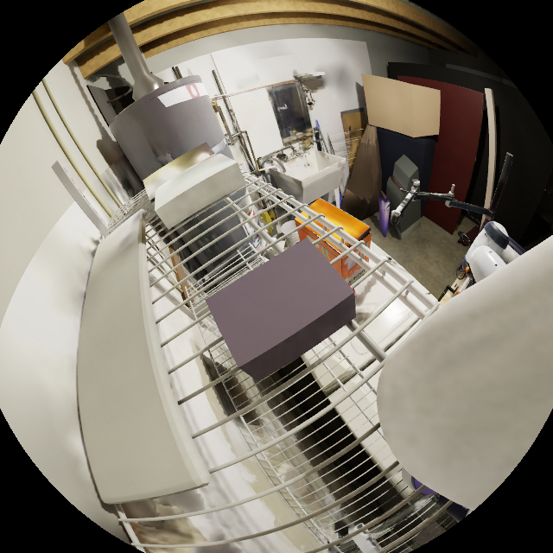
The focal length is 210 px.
Estimate depth: the long flat slab located at [128, 416]. Answer in inches. Return JSON.
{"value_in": 3.8}

Let me know the depth of the purple block located at [263, 319]. Answer in inches. Return JSON.
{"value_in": 4.1}

depth check: the spot at pixel [395, 415] beyond the white block located at [215, 180]? Return JSON.
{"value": false}

Less than 15 inches between the lens and the spot at pixel [141, 294]? Return JSON.
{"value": true}

how far past the spot at pixel [69, 184] is the spot at pixel [123, 198], depth-wise
Answer in inches. Return JSON.
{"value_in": 15.2}

Please compare the spot at pixel [219, 179] and the spot at pixel [292, 257] and say which is nearer to the camera. Return JSON.
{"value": "spot at pixel [292, 257]"}

